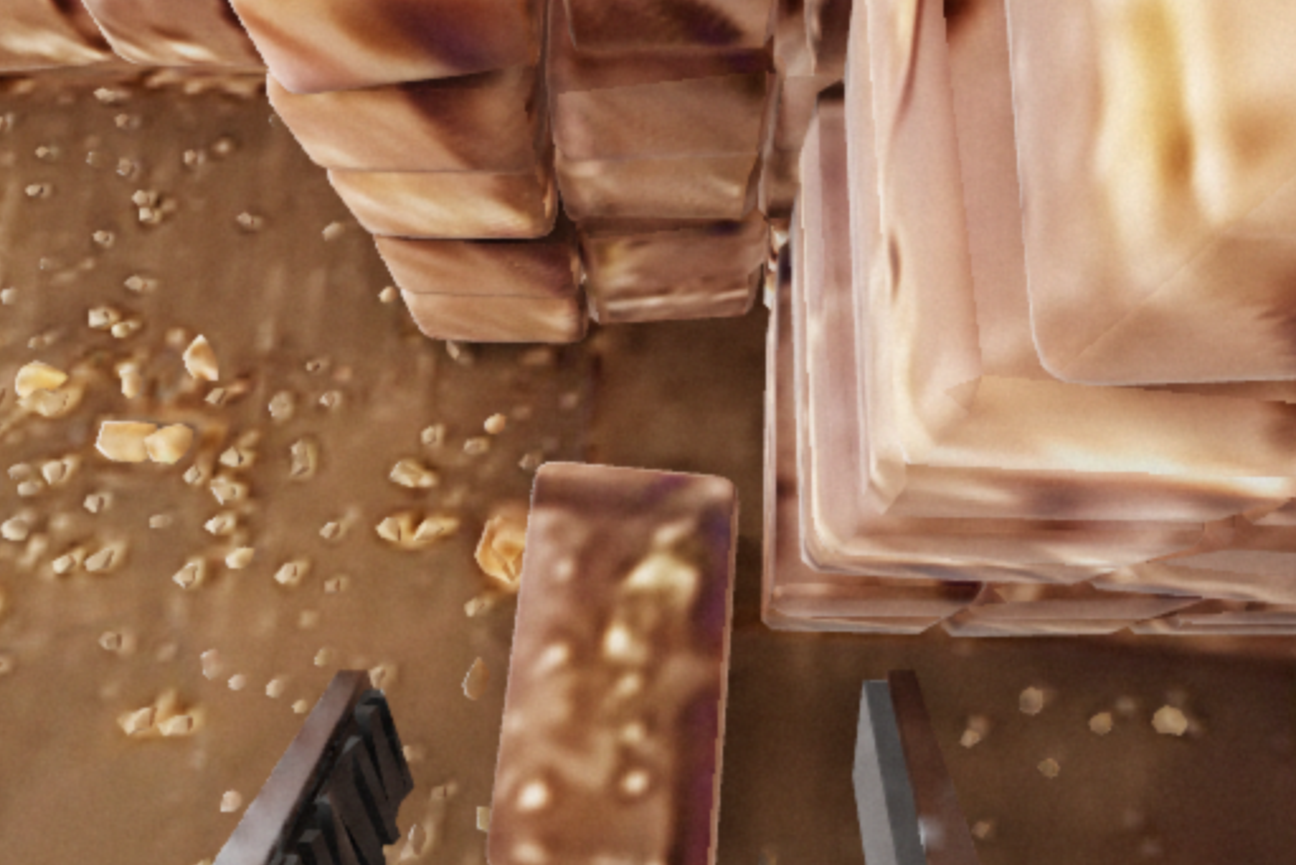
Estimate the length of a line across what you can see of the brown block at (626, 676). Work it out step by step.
Actual size ≈ 2.9 cm
Edge pixels: (510, 666), (727, 686)
Size in the image = √((727 - 510)² + (686 - 666)²) = 218 px
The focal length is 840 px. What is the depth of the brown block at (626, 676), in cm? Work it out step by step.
Distance = focal length · actual size / size in the image = 840 · 2.9 / 218 = 11.2 cm
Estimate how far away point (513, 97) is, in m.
0.10
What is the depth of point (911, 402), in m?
0.06
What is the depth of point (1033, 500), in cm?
7.6
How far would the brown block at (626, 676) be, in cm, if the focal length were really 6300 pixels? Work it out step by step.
Distance = focal length · actual size / size in the image = 6300 · 2.9 / 218 = 83.8 cm
